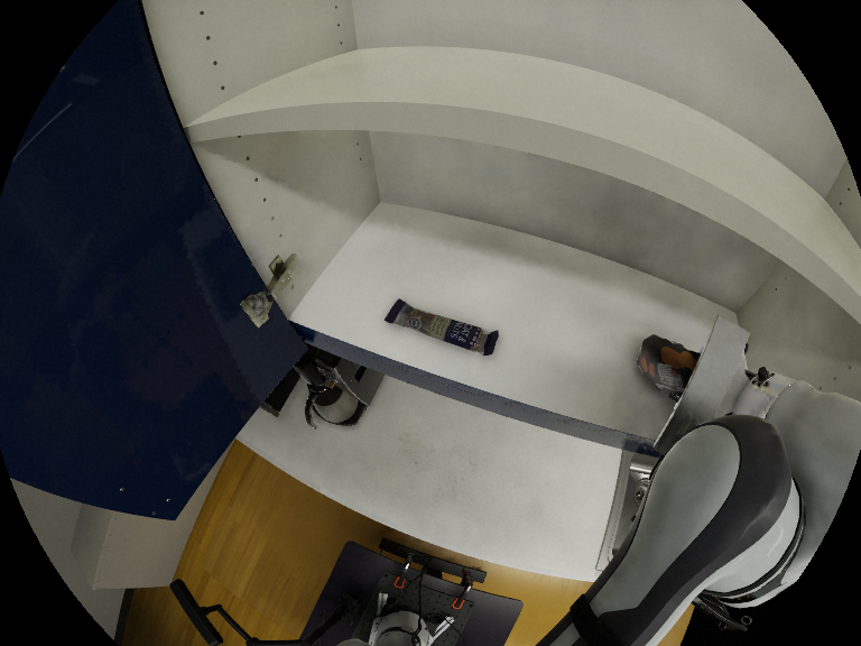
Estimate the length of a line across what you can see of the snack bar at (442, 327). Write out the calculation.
True size ≈ 15.9 cm
Opposite edges: (390, 310), (495, 344)
Size in the image = √((495 - 390)² + (344 - 310)²) = 110 px
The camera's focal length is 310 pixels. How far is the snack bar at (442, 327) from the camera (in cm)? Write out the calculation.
Depth = focal length × true size / size in the image = 310 × 15.9 / 110 = 44.8 cm
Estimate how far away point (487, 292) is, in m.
0.483
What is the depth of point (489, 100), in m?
0.137
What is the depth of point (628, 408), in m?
0.362
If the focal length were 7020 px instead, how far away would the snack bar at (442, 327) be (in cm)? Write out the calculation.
Depth = focal length × true size / size in the image = 7020 × 15.9 / 110 = 1014.7 cm
